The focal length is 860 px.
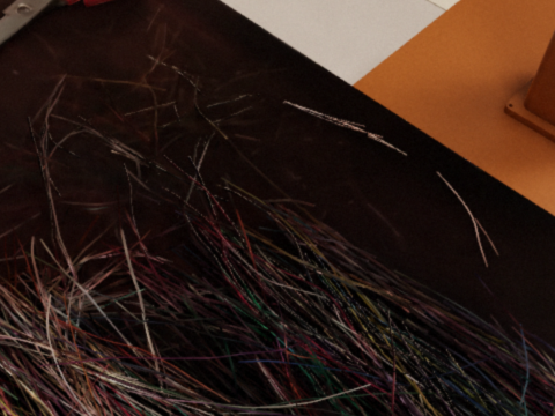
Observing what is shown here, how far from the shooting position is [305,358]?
446 mm

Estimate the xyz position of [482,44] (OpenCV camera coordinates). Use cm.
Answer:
(33.2, -26.5, 139.9)

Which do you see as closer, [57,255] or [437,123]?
[57,255]

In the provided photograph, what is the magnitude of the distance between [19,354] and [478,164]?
0.910 m

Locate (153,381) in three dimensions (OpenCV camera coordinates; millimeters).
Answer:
(-64, 90, 448)

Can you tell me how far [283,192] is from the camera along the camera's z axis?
1.713ft

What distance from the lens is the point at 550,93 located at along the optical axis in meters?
1.246

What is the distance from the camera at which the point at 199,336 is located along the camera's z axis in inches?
18.05

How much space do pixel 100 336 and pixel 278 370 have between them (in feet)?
0.313

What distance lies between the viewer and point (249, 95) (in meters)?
0.591

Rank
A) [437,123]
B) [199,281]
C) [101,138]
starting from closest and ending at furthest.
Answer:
1. [199,281]
2. [101,138]
3. [437,123]

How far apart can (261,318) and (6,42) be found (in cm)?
29.1

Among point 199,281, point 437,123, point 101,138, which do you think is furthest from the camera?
point 437,123

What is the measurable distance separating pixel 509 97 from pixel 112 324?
3.295ft

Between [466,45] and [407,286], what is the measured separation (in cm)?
97.8

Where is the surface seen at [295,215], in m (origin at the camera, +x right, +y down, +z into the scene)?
(0.010, 0.004, 0.491)

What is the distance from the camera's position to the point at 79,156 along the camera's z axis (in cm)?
53.5

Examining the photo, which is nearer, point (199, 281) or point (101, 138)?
point (199, 281)

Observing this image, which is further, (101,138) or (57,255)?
(101,138)

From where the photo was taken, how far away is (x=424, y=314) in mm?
478

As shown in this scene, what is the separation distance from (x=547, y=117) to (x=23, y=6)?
879 mm

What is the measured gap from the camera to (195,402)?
1.391 ft

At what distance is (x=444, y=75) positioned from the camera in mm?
1343
